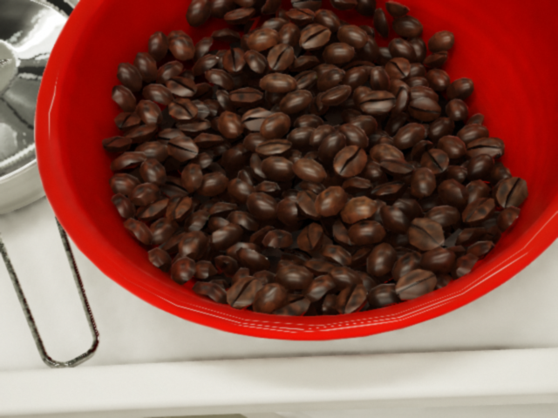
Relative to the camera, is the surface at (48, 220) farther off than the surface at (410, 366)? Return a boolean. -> True
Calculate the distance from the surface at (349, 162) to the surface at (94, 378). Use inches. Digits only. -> 3.7
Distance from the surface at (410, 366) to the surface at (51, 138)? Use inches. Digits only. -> 4.6
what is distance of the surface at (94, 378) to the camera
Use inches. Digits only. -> 9.9
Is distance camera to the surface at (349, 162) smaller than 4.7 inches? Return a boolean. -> False
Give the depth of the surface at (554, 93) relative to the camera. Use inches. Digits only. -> 10.6
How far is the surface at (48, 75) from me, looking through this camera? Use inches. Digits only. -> 10.7
